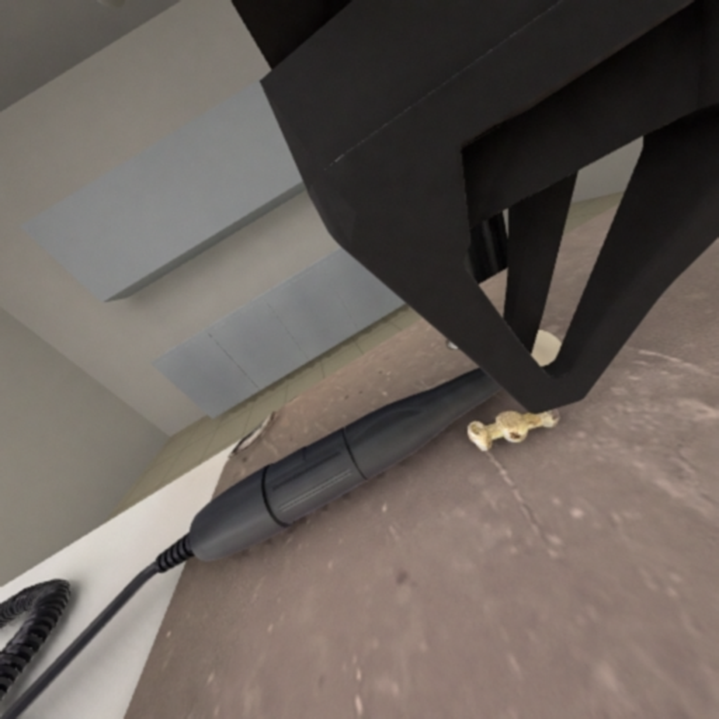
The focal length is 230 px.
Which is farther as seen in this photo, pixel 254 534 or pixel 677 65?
pixel 254 534

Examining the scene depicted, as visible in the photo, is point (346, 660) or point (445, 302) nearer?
point (445, 302)

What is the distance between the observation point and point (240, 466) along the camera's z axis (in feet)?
0.549

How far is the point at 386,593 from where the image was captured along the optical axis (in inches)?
2.86

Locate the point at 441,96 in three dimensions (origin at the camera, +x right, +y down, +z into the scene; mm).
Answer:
(8, -25, 22)

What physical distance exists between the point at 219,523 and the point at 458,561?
0.093m

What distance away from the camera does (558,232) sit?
0.222ft

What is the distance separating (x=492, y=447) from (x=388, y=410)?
4.4cm

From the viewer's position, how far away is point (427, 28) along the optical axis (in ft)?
0.067

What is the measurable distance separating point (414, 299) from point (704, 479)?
9.4 centimetres

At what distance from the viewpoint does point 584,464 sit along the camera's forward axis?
7.5 cm

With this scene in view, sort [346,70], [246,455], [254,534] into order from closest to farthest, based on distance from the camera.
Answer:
[346,70] → [254,534] → [246,455]

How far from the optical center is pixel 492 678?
5.2 centimetres

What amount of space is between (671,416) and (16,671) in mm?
305

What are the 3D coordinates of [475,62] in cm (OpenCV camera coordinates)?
(1.1, -2.7, 2.1)

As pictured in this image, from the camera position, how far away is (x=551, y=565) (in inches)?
2.41

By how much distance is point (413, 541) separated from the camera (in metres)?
0.080
